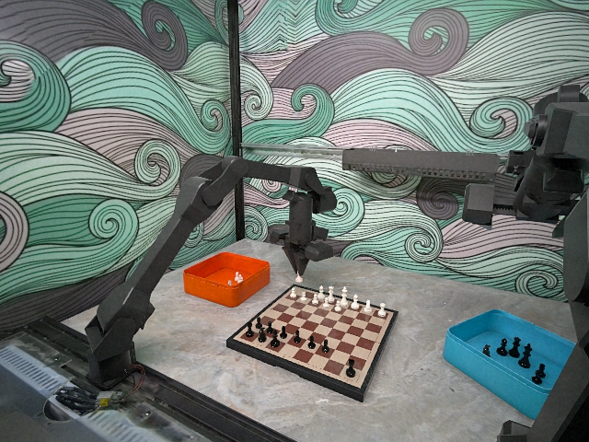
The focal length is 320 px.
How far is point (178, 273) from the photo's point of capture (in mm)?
990

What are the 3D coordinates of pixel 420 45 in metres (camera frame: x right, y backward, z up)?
(0.362, -0.915, 0.506)

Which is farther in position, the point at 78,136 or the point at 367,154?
the point at 367,154

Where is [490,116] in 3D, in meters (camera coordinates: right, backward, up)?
(0.542, -0.876, 0.288)

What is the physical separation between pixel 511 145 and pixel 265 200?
2.737ft

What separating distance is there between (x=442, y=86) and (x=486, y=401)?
31.37 inches

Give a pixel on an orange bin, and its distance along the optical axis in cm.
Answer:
[203,281], 82.0 cm

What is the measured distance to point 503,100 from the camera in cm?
85.4

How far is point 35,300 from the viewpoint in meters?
0.726

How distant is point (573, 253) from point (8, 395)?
75.9 centimetres

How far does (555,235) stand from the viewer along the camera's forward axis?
507 millimetres

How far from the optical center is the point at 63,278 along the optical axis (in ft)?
2.534

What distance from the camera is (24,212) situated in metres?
0.689

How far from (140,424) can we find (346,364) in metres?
0.346

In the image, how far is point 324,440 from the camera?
0.457 m

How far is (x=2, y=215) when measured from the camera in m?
0.656

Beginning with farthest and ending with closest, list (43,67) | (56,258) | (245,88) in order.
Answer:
(245,88) → (56,258) → (43,67)

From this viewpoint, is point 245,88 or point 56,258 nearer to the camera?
point 56,258
